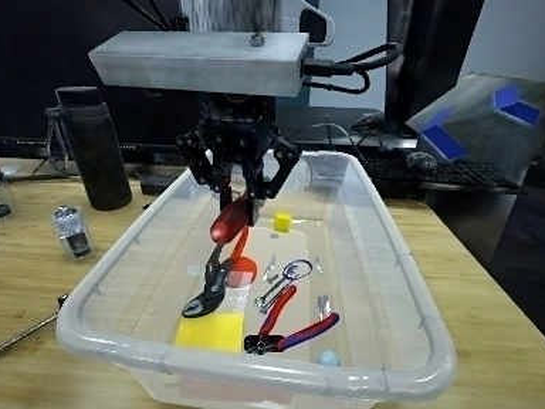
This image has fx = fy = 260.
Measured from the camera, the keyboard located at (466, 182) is 57.4 centimetres away.
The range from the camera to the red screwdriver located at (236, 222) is 27.9 centimetres.
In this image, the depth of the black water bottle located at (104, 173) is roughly 50.3 centimetres.
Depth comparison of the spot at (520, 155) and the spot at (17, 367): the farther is the spot at (520, 155).
